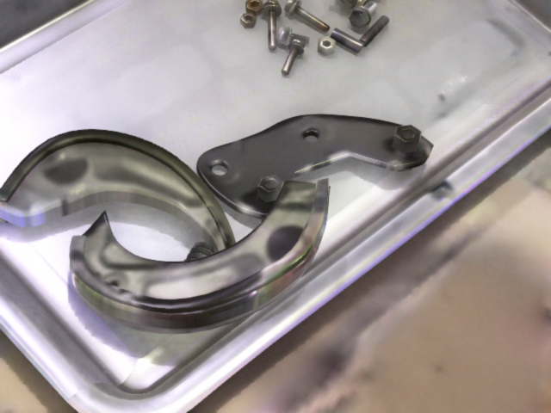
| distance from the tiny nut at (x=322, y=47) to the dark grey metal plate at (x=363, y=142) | 6 cm. |
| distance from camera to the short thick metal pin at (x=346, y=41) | 49 cm. |
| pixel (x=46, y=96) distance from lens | 46 cm. |
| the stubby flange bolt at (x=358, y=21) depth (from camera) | 49 cm. |
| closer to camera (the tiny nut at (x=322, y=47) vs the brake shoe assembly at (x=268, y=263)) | The brake shoe assembly. |
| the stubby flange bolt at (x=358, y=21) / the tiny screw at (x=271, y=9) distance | 4 cm. |
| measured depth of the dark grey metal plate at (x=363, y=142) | 45 cm. |
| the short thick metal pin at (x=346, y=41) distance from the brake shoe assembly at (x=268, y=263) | 15 cm. |
